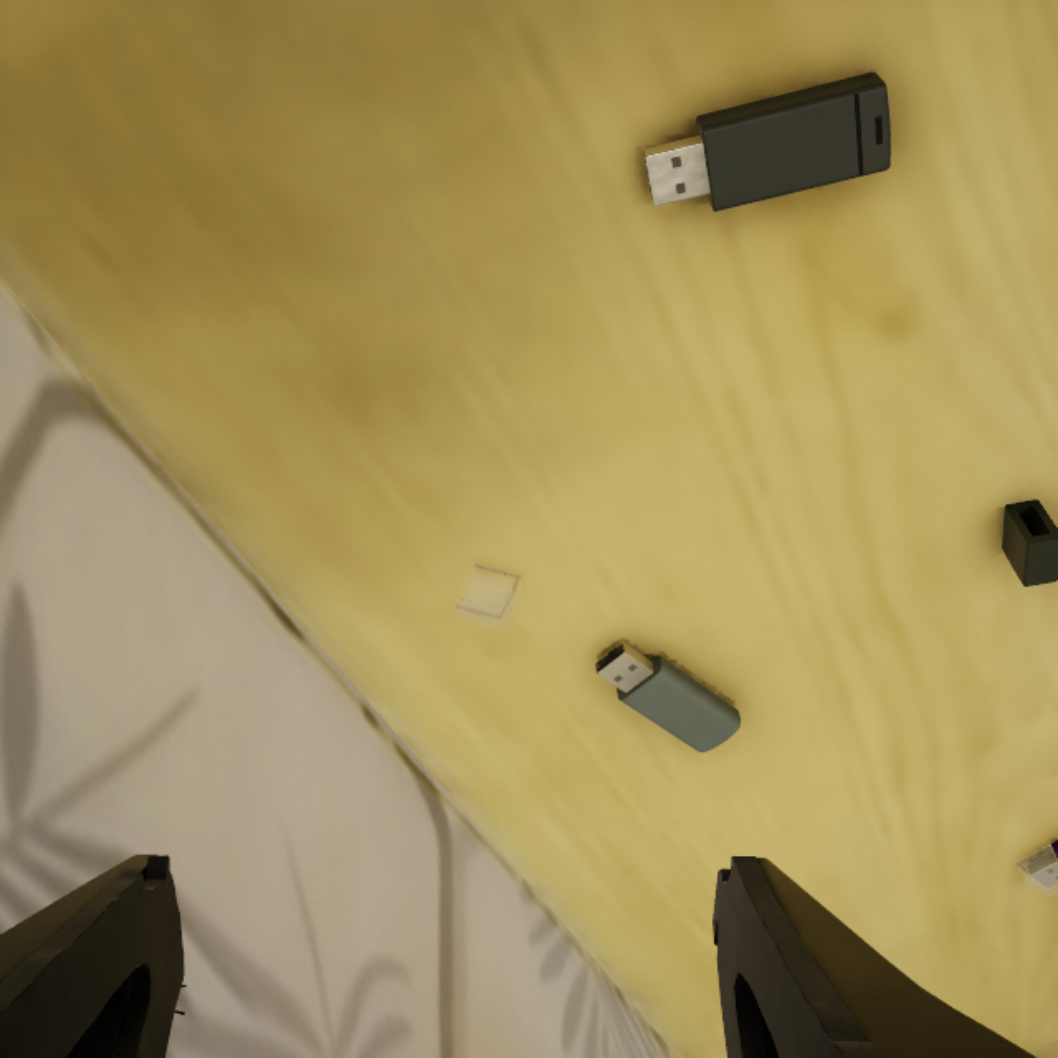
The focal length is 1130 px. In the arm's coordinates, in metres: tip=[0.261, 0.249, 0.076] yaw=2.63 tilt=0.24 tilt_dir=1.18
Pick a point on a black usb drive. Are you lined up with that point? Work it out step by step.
Black usb drive: at (729, 162)
Spot straight below the gripper: (467, 260)
Error right in the image ≈ 0.058 m
Error up in the image ≈ 0.026 m
Image right, in the arm's axes = (cos(yaw), sin(yaw)) = (cos(2.63), sin(2.63)) = (-0.872, 0.490)
Image up, in the arm's axes = (-sin(yaw), cos(yaw)) = (-0.490, -0.872)
Move = error right × image right + error up × image up = 0.058 × (-0.872, 0.490) + 0.026 × (-0.490, -0.872) = (-0.063, 0.006) m
Target = tip + move = (0.261, 0.249) + (-0.063, 0.006) = (0.198, 0.255) m
Distance to move = √((-0.063)² + 0.006²) = 0.063 m
Lined up (within 0.02 m)? 0.063 ≥ 0.02, so no
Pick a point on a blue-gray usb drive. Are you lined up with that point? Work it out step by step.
Blue-gray usb drive: at (658, 700)
Spot straight below the gripper: (467, 260)
Error right in the image ≈ 0.053 m
Error up in the image ≈ -0.139 m
Image right, in the arm's axes = (cos(yaw), sin(yaw)) = (cos(2.63), sin(2.63)) = (-0.872, 0.490)
Image up, in the arm's axes = (-sin(yaw), cos(yaw)) = (-0.490, -0.872)
Move = error right × image right + error up × image up = 0.053 × (-0.872, 0.490) + (-0.139) × (-0.490, -0.872) = (0.022, 0.147) m
Target = tip + move = (0.261, 0.249) + (0.022, 0.147) = (0.283, 0.396) m
Distance to move = √(0.022² + 0.147²) = 0.149 m
Lined up (within 0.02 m)? 0.149 ≥ 0.02, so no
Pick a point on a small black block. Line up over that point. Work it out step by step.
Small black block: at (1027, 526)
Spot straight below the gripper: (467, 260)
Error right in the image ≈ 0.153 m
Error up in the image ≈ -0.080 m
Image right, in the arm's axes = (cos(yaw), sin(yaw)) = (cos(2.63), sin(2.63)) = (-0.872, 0.490)
Image up, in the arm's axes = (-sin(yaw), cos(yaw)) = (-0.490, -0.872)
Move = error right × image right + error up × image up = 0.153 × (-0.872, 0.490) + (-0.080) × (-0.490, -0.872) = (-0.094, 0.145) m
Target = tip + move = (0.261, 0.249) + (-0.094, 0.145) = (0.167, 0.394) m
Distance to move = √((-0.094)² + 0.145²) = 0.173 m
Lined up to begin with (within 0.02 m)? 0.173 ≥ 0.02, so no
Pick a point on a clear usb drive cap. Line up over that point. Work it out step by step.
Clear usb drive cap: at (500, 594)
Spot straight below the gripper: (467, 260)
Error right in the image ≈ 0.006 m
Error up in the image ≈ -0.096 m
Image right, in the arm's axes = (cos(yaw), sin(yaw)) = (cos(2.63), sin(2.63)) = (-0.872, 0.490)
Image up, in the arm's axes = (-sin(yaw), cos(yaw)) = (-0.490, -0.872)
Move = error right × image right + error up × image up = 0.006 × (-0.872, 0.490) + (-0.096) × (-0.490, -0.872) = (0.042, 0.087) m
Target = tip + move = (0.261, 0.249) + (0.042, 0.087) = (0.303, 0.336) m
Distance to move = √(0.042² + 0.087²) = 0.097 m
Lined up to begin with (within 0.02 m)? 0.097 ≥ 0.02, so no
